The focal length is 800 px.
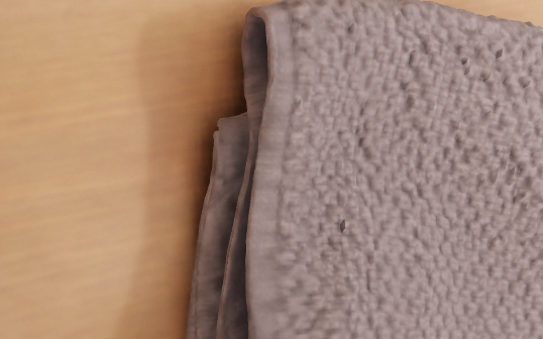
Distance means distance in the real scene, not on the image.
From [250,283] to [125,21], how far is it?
72 millimetres

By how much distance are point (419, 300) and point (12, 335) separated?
9.8cm

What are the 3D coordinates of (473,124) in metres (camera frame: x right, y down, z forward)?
(0.054, -0.012, 0.215)

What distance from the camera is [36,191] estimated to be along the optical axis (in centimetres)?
18.8

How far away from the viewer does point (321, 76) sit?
191mm

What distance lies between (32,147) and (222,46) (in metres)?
0.06

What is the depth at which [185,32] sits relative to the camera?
20.8 centimetres

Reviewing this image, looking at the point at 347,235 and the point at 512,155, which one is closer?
the point at 347,235

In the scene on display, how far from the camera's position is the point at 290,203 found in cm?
19.1

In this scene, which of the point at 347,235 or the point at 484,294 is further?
the point at 484,294

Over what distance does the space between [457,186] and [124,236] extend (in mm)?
89

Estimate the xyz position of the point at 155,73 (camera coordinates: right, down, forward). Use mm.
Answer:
(-29, -24, 203)

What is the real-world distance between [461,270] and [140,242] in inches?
3.36

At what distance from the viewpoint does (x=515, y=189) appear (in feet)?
0.73

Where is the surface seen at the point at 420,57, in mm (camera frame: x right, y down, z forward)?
(38, -29, 205)

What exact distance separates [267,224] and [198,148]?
0.03m

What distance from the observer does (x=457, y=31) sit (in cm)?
20.9

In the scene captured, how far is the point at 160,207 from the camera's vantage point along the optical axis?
202 millimetres

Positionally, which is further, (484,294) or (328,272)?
(484,294)

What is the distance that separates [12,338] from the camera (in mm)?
184

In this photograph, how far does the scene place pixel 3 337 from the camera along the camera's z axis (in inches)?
7.21
